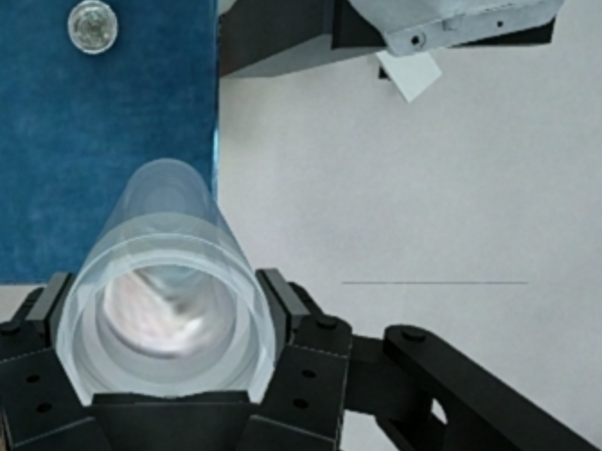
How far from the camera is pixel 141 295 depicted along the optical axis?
0.188 metres

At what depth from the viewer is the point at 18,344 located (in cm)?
8.3

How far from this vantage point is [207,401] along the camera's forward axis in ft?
0.268

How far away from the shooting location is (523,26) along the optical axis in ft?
1.602

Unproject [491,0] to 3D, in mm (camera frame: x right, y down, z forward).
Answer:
(128, -173, 388)

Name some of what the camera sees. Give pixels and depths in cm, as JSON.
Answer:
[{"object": "clear cylinder", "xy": [177, 203], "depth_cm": 15.1}]

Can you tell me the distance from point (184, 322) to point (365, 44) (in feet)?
1.179

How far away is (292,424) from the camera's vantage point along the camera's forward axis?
0.231 feet

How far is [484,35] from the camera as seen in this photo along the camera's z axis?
478 mm

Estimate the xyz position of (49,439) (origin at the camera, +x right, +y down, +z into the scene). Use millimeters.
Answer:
(-36, 31, 53)

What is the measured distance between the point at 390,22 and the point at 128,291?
1.171 ft

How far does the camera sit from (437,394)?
99mm

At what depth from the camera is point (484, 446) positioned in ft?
0.296
